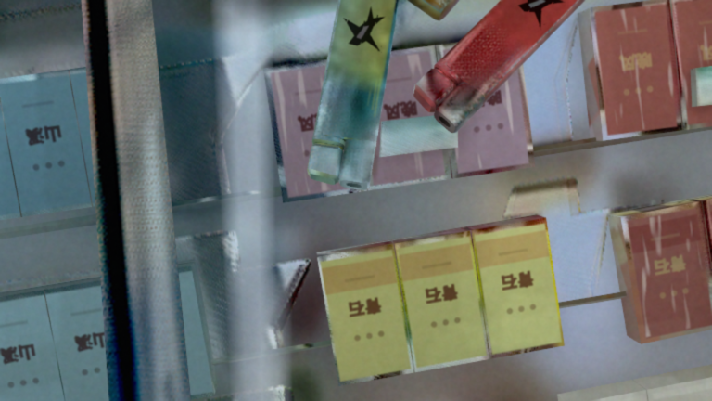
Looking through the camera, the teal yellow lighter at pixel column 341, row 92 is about eleven inches away.
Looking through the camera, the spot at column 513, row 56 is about eleven inches away.
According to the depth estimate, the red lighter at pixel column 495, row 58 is eleven inches from the camera.
